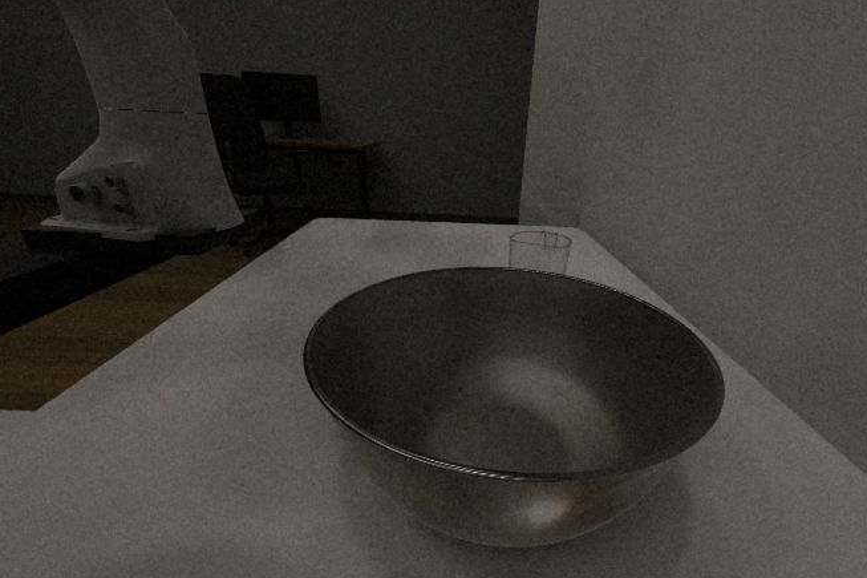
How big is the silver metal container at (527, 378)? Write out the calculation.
True size ~ 17.2 cm
Opposite edges: (325, 407), (721, 407)
Apparent size = 721 - 325 = 396 px
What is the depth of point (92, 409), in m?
0.285
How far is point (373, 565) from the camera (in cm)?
19.6
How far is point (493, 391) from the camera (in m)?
0.320
